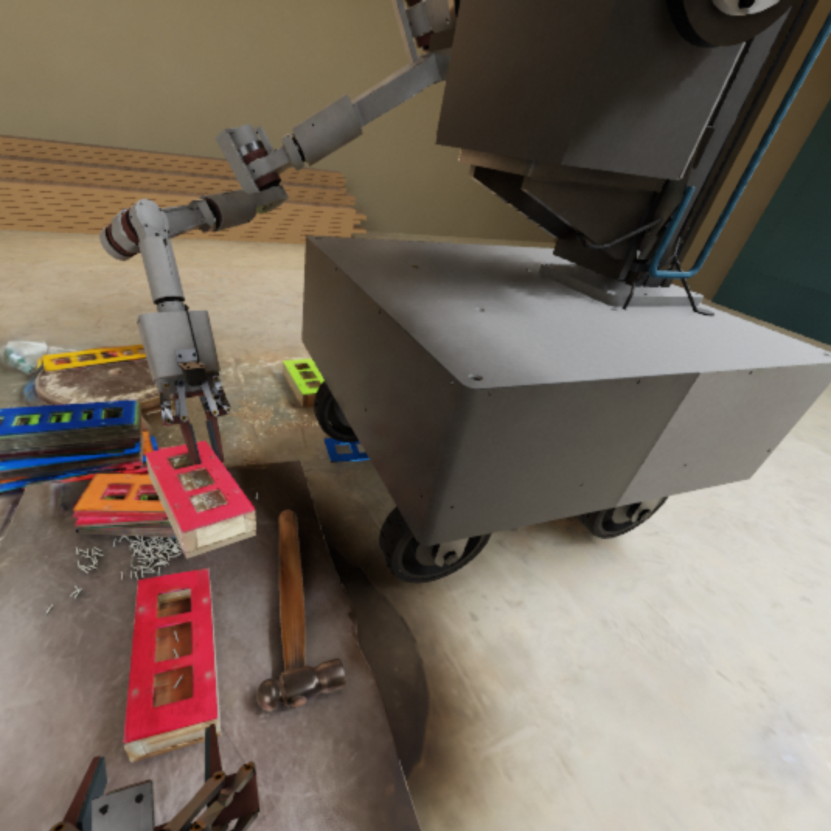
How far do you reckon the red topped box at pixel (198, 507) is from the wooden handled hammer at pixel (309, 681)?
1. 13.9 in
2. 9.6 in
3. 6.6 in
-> 2
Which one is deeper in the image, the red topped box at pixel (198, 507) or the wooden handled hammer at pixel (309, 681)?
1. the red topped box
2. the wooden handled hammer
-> 1
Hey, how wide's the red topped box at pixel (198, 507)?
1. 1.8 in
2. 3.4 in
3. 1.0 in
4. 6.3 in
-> 2
